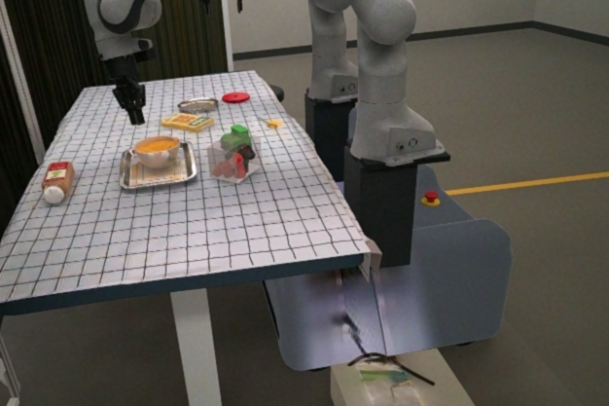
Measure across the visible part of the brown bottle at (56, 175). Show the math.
Actual size ≈ 6.7 cm
Opposite edges: (45, 172), (72, 181)
Apparent size = √((72 - 45)² + (181 - 172)²) = 28 px
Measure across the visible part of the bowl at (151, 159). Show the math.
Actual size ≈ 10.7 cm
Opposite edges: (135, 151), (179, 151)
Apparent size = 179 - 135 = 44 px
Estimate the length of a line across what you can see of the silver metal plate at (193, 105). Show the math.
Actual size ≈ 13.5 cm
Opposite edges: (178, 105), (216, 105)
Apparent size = 216 - 178 = 38 px
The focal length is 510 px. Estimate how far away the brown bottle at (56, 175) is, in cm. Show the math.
Depth = focal length × actual size / apparent size = 510 × 6.7 / 28 = 122.0 cm
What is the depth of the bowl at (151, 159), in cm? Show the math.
Depth = focal length × actual size / apparent size = 510 × 10.7 / 44 = 124.0 cm
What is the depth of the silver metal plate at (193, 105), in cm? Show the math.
Depth = focal length × actual size / apparent size = 510 × 13.5 / 38 = 181.2 cm
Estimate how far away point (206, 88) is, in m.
1.95
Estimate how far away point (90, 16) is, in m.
1.21
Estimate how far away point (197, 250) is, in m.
0.95
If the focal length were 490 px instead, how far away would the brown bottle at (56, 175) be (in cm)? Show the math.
Depth = focal length × actual size / apparent size = 490 × 6.7 / 28 = 117.2 cm
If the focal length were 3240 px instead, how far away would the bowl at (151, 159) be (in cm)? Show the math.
Depth = focal length × actual size / apparent size = 3240 × 10.7 / 44 = 787.9 cm
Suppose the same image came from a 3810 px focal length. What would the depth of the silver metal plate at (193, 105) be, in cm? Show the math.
Depth = focal length × actual size / apparent size = 3810 × 13.5 / 38 = 1353.6 cm
